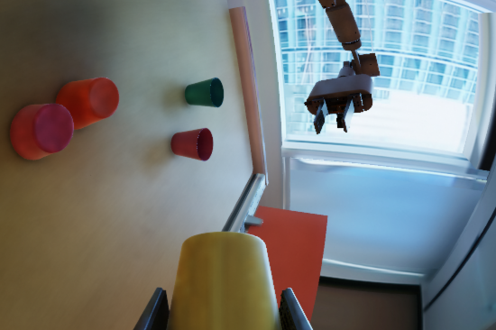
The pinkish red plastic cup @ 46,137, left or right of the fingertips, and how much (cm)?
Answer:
left: 19.2 centimetres
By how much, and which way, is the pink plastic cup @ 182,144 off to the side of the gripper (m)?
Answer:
left: 0.097 metres
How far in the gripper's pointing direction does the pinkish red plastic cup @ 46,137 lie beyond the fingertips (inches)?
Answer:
3.1 inches
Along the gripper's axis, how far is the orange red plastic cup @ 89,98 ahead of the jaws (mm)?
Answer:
129 millimetres
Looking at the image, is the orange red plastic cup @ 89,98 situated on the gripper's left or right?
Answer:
left
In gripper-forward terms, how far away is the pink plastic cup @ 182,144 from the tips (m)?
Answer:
0.386 metres
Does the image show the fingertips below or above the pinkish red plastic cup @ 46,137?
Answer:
below
